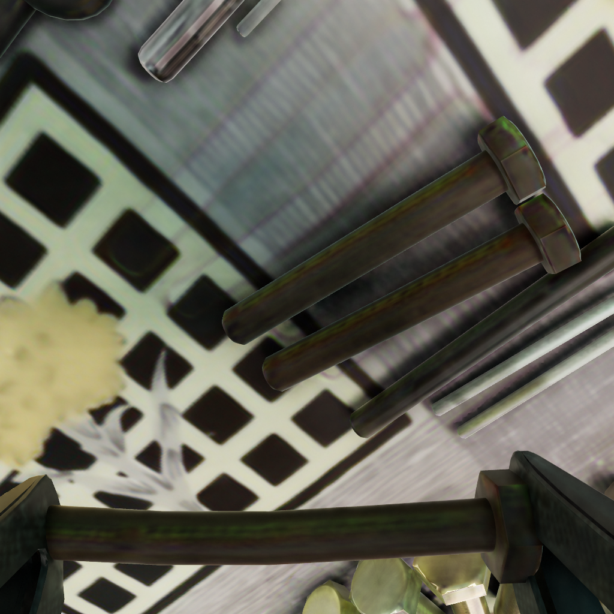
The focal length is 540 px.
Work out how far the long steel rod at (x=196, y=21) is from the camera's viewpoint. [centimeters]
Roughly 9.1 cm from the viewpoint.

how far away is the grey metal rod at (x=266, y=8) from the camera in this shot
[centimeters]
Around 9.4 cm.

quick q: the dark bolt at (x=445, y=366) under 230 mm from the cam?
yes

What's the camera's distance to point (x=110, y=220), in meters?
Roughly 0.115 m.

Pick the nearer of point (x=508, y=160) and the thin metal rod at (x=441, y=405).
Point (x=508, y=160) is nearer.

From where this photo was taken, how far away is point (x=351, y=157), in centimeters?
Point (x=351, y=157) sits about 11.0 cm away.

